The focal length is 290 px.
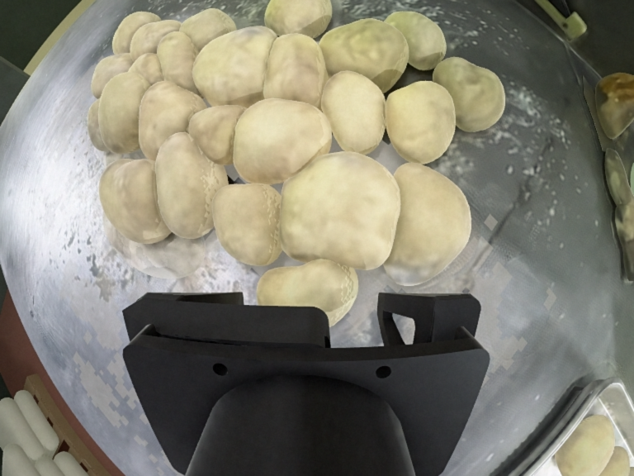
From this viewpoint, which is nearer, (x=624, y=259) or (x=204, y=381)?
(x=204, y=381)

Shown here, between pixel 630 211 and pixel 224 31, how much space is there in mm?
433

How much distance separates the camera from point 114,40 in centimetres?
21.5

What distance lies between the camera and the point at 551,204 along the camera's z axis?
0.631ft

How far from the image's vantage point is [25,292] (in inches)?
9.18

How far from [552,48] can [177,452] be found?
1.535 ft

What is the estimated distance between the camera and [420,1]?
225 millimetres

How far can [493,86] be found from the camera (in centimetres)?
16.2

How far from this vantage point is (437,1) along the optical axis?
22.4 cm

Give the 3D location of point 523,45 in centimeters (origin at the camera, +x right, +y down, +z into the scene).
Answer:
(23.1, -21.5, 21.0)

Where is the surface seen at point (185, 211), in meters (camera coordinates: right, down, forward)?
(-0.087, -0.017, 0.175)

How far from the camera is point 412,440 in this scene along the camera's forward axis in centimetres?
6.9

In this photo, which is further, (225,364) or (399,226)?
(399,226)

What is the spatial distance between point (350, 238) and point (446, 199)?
63mm

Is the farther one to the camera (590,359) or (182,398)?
(590,359)

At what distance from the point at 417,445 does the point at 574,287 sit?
231 mm

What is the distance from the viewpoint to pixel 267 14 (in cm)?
20.9
